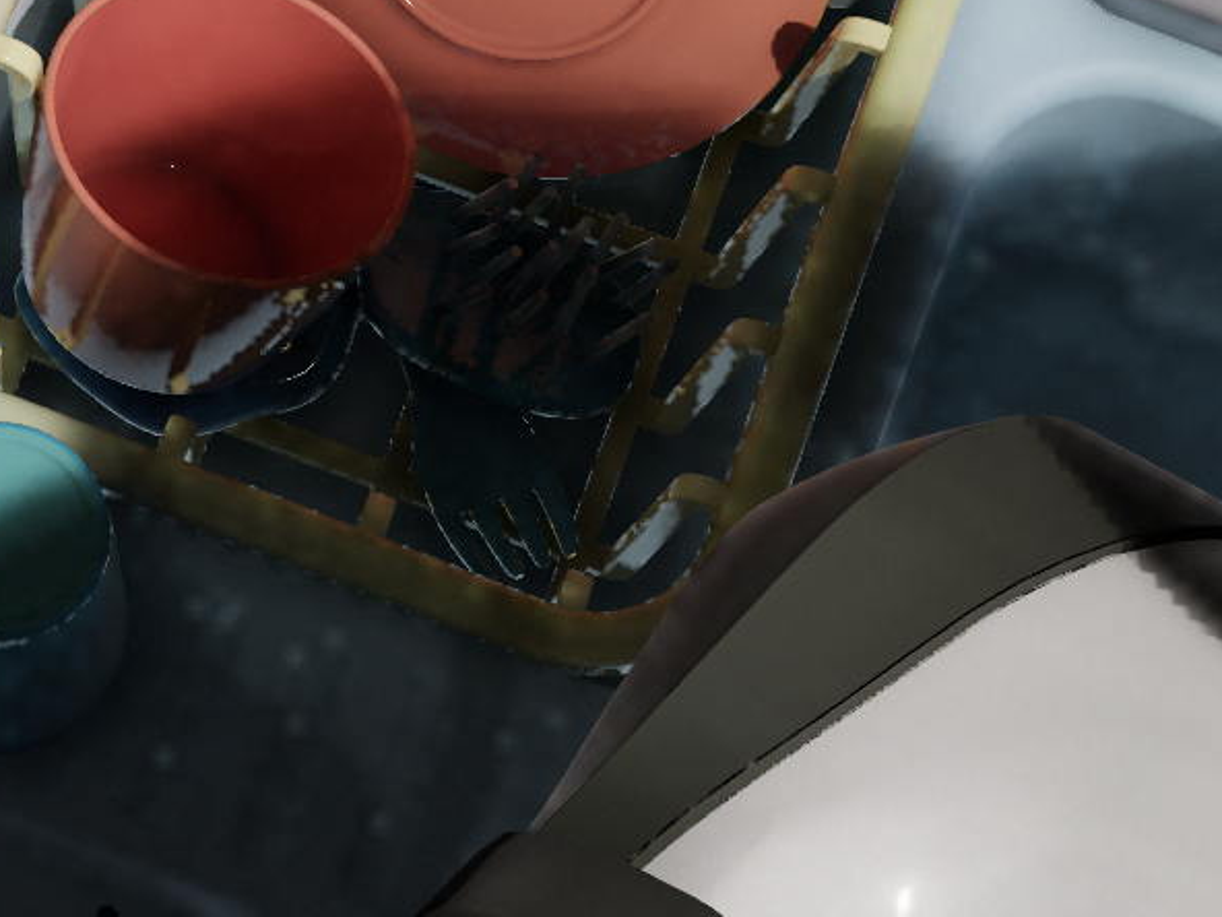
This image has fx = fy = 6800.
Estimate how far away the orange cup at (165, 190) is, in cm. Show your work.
Physical size ~ 6.4 cm
Edge pixels: (45, 322), (329, 12)
Size in pixels = sqrt((329 - 45)**2 + (322 - 12)**2) = 420 px
Distance = focal length * physical size / size in pixels = 6800 * 6.4 / 420 = 103.6 cm
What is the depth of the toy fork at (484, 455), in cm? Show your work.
Physical size ~ 1.9 cm
Edge pixels: (421, 481), (534, 435)
Size in pixels = sqrt((534 - 421)**2 + (481 - 435)**2) = 122 px
Distance = focal length * physical size / size in pixels = 6800 * 1.9 / 122 = 105.9 cm
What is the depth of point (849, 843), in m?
0.67
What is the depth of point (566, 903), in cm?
65.4
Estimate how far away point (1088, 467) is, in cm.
71.1
